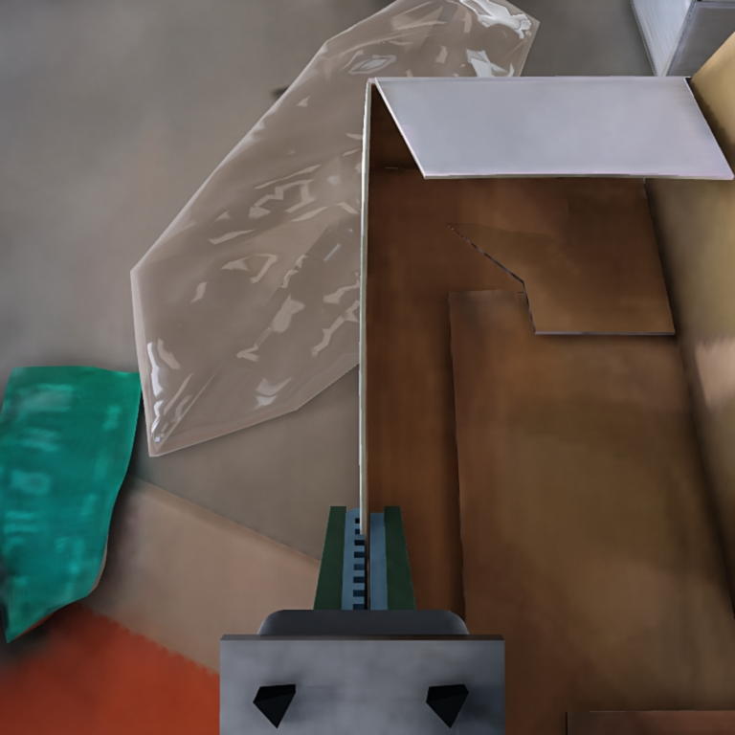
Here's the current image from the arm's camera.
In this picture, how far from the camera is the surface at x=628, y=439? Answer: 0.225 meters
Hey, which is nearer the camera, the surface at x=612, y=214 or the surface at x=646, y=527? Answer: The surface at x=646, y=527
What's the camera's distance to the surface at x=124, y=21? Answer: 0.357 meters
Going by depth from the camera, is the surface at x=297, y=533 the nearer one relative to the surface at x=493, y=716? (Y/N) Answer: N
